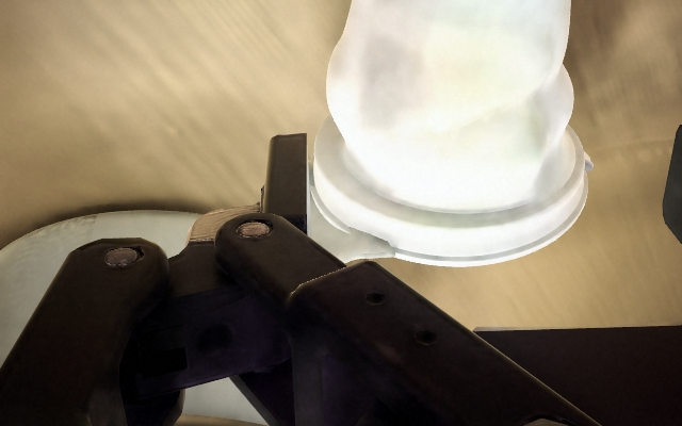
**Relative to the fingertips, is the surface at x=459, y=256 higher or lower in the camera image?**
lower

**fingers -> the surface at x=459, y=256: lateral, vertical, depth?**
left 0.1 centimeters / down 3.0 centimeters / forward 0.9 centimeters

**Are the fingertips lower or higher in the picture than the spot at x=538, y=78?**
lower

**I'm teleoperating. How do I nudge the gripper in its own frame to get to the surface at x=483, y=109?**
right 0.1 centimeters / up 0.7 centimeters / forward 0.9 centimeters

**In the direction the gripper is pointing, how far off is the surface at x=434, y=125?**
about 0.9 centimeters

